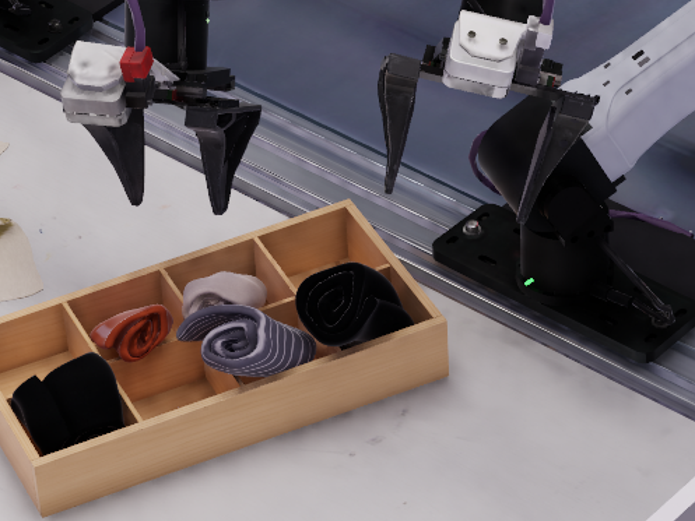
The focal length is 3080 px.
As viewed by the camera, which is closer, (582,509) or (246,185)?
(582,509)

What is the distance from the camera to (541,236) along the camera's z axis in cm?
216.6

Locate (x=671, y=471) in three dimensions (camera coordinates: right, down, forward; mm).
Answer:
(219, 143, 2084)

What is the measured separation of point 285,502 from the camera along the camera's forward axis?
6.809ft

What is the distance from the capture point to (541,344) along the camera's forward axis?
87.40 inches

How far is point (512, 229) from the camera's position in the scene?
226.7cm

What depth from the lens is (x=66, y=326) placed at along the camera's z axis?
2.182 m

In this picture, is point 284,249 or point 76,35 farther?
point 76,35

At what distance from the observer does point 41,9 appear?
2.520 m

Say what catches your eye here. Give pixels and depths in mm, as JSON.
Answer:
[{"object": "striped rolled cloth", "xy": [234, 331], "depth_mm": 2085}, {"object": "rust-red rolled cloth", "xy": [134, 340], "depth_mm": 2106}, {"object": "black rolled cloth", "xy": [350, 301], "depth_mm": 2112}]

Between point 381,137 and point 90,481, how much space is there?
1.460 ft

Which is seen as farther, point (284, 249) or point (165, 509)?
point (284, 249)

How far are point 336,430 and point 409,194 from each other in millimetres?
265

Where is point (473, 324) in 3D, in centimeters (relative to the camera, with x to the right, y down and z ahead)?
(9.0, 4.6, 221.3)

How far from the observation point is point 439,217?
2.305 metres

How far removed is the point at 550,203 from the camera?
2.110 m

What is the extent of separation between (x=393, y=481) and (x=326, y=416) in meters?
0.079

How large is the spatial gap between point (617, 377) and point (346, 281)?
0.210 meters
